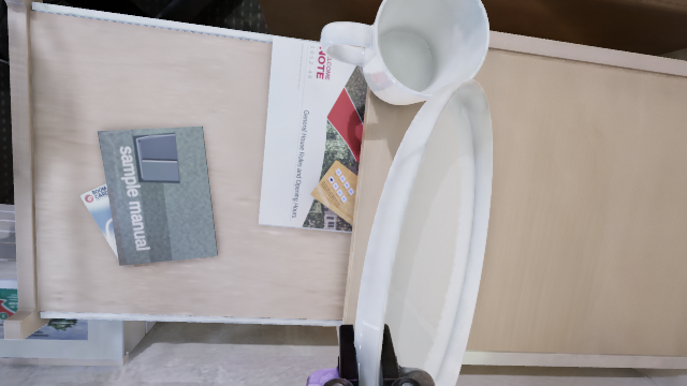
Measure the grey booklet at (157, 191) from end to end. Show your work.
True size ≈ 15.3 cm
Endpoints: (150, 128), (165, 261)
Apparent size = sqrt((165 - 150)^2 + (261 - 128)^2) = 134 px
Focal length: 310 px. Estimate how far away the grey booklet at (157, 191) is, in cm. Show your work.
Depth = focal length * true size / apparent size = 310 * 15.3 / 134 = 35.4 cm
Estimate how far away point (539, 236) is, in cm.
38.3
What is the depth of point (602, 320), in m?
0.409
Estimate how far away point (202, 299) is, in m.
0.384
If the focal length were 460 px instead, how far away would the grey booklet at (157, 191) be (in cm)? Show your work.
Depth = focal length * true size / apparent size = 460 * 15.3 / 134 = 52.5 cm
